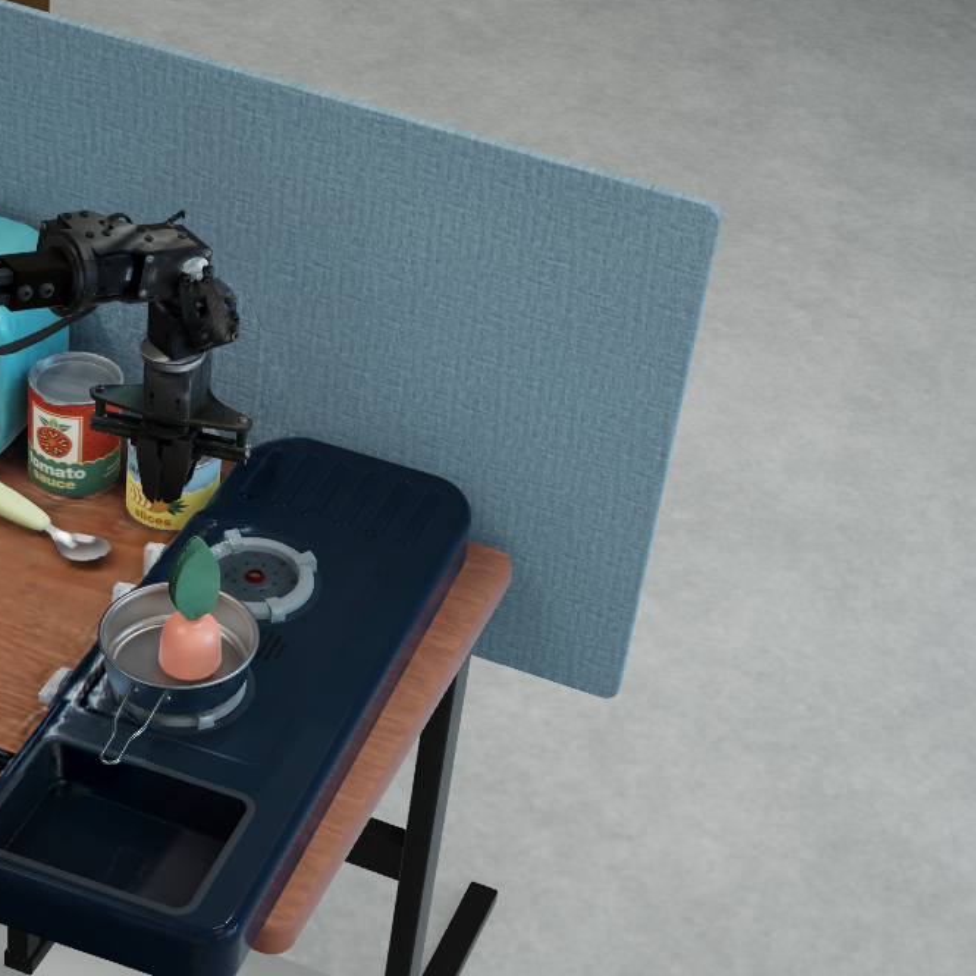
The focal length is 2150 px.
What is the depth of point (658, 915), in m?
2.228
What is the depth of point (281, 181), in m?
1.483
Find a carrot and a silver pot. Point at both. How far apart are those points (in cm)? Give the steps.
Carrot: at (195, 562), depth: about 130.2 cm
Silver pot: at (125, 627), depth: about 135.5 cm
Difference across the image: about 6.9 cm
Depth difference = 135.5 - 130.2 = 5.3 cm
Total distance = sqrt(difference across the image^2 + depth difference^2) = sqrt(6.9^2 + 5.3^2) = 8.7 cm
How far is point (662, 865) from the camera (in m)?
2.286
